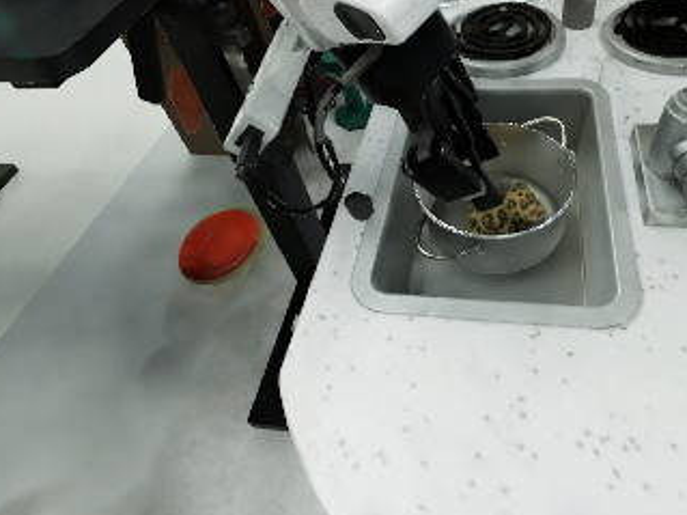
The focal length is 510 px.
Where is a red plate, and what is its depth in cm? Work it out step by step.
Position in the image: (225, 240)
Opposite edges: (187, 275), (249, 213)
Span in pixels = √((249 - 187)² + (275 - 213)²) = 88 px
Physical span ≈ 17.9 cm
Depth = focal length · physical span / span in pixels = 510 · 17.9 / 88 = 103.7 cm
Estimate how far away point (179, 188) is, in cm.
130.9
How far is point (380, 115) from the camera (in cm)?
47.6
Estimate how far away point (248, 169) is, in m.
0.288
